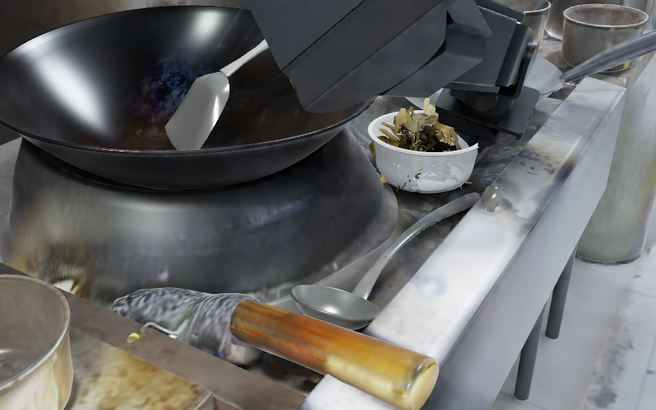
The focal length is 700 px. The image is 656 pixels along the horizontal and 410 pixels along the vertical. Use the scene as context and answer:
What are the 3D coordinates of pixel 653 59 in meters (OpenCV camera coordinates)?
(0.822, -0.367, 1.775)

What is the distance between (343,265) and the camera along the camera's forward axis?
73.5 cm

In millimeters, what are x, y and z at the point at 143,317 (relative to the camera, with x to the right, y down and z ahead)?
(-166, 101, 625)

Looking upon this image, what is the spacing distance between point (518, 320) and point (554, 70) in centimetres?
45.5

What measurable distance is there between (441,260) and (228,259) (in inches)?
8.10

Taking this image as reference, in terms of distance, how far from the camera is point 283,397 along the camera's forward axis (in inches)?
20.48

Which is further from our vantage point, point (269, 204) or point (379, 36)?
point (269, 204)

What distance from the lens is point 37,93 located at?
81.1cm

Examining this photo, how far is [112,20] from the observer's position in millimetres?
928

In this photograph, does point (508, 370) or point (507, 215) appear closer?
point (507, 215)

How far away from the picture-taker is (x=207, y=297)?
2.021 feet

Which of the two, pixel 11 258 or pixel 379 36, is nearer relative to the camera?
pixel 379 36

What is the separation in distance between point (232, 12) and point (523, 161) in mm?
442

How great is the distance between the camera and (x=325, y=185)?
74.8cm

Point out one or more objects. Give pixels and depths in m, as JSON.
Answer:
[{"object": "steel wok spatula", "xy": [185, 136], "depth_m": 0.798}, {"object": "steel ladle", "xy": [351, 309], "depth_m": 0.669}]

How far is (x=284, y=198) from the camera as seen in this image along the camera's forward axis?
2.353 feet

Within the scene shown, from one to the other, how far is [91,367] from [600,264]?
1.80 metres

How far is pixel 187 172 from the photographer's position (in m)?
0.64
